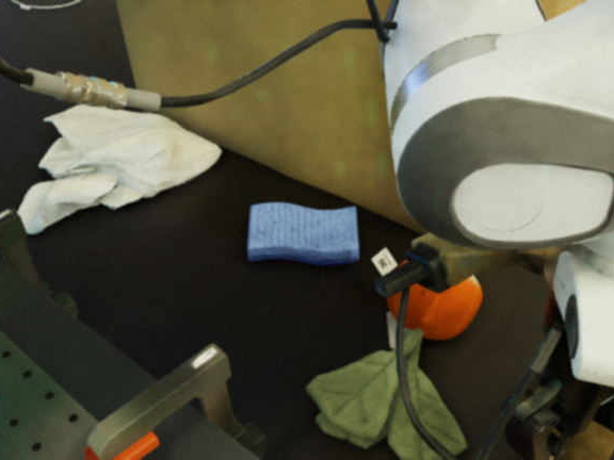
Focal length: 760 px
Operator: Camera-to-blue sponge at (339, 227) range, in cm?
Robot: 75.9
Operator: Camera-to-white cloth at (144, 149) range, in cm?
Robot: 82.6
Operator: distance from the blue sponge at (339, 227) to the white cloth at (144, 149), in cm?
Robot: 23.6
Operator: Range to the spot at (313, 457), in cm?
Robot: 59.2
